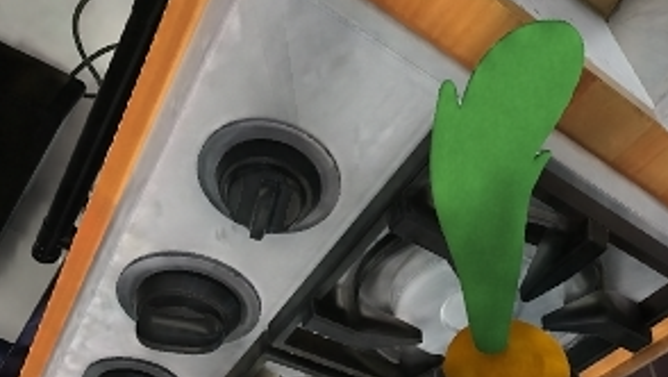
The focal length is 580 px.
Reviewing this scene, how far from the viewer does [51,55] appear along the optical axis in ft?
2.865

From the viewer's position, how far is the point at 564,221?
8.15 inches

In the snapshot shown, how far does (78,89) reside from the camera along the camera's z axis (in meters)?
0.867

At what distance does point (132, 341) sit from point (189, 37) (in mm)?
154

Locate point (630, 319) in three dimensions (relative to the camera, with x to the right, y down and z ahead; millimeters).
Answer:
(127, 55, 226)

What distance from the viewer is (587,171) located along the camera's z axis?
0.668ft

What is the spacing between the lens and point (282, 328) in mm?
251

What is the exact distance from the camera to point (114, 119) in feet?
0.968

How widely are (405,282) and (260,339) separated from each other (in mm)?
80

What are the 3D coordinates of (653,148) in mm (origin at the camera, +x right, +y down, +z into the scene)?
(121, -15, 207)

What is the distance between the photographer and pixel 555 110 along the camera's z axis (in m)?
0.131

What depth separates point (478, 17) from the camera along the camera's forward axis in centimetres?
18.5

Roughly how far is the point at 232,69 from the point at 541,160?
0.101 meters
